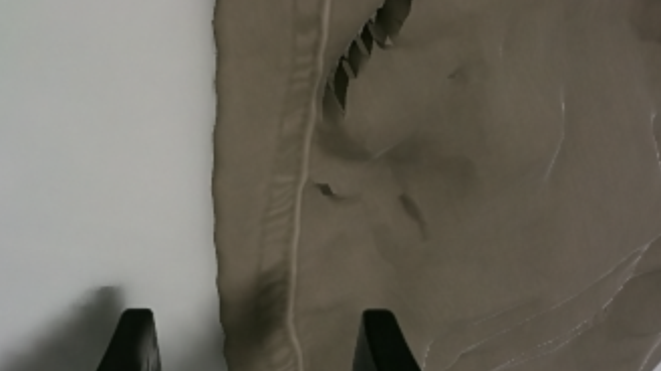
1. Give me the fingertip distance to the surface at (305, 1).
A) 1.4 centimetres B) 6.4 centimetres C) 3.0 centimetres
B
2. The surface at (629, 303), relative to the gripper: left side or right side?
A) right B) left
A
3. Ignoring left-right and up-down, how far ahead of the fingers along the tool axis is the surface at (629, 303)?
A) 2.3 centimetres B) 9.4 centimetres C) 1.1 centimetres D) 4.6 centimetres
B
